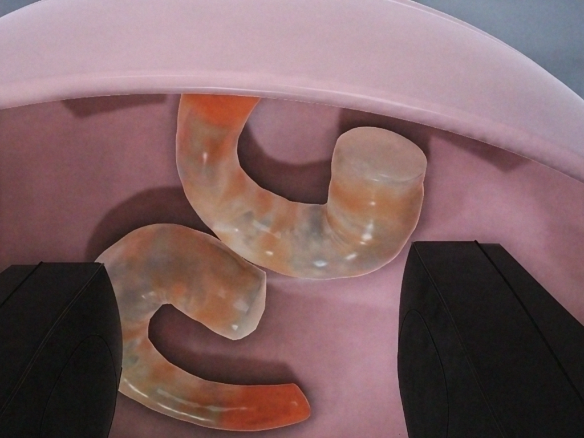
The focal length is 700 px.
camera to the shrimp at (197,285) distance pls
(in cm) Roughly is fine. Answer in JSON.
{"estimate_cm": 13}
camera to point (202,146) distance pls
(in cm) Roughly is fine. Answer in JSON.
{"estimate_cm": 11}
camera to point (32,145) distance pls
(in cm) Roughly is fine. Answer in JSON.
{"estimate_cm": 12}
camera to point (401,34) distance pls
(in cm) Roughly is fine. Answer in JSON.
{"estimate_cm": 6}
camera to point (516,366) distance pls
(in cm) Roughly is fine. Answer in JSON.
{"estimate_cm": 7}
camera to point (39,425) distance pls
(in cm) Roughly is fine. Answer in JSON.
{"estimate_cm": 7}
